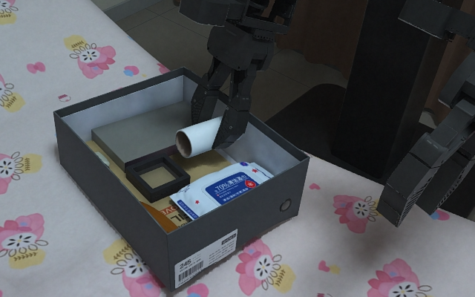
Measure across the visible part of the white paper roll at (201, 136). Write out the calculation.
Real span ≈ 4.3 cm
Edge pixels: (197, 124), (206, 151)
Apparent span = √((206 - 197)² + (151 - 124)²) = 28 px
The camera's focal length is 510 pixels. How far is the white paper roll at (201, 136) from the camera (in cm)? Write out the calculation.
Depth = focal length · real span / apparent span = 510 · 4.3 / 28 = 78.3 cm
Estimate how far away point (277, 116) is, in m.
1.459
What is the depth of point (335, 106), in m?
1.515
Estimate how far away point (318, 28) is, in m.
2.051
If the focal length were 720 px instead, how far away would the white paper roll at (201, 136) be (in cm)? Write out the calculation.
Depth = focal length · real span / apparent span = 720 · 4.3 / 28 = 110.6 cm
